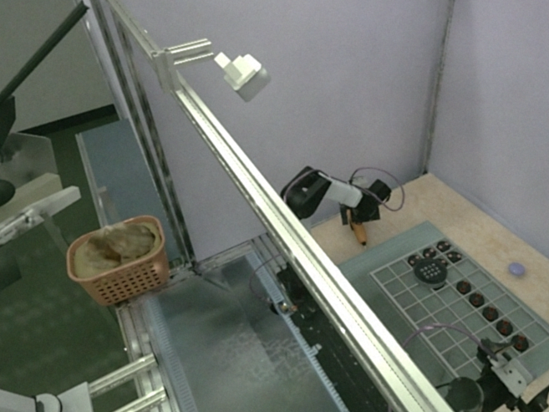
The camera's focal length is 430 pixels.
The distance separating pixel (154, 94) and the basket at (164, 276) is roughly 0.63 metres.
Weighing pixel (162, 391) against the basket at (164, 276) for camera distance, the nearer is pixel (162, 391).
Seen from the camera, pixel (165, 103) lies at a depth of 1.17 metres.
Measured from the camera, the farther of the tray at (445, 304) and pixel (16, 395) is the tray at (445, 304).
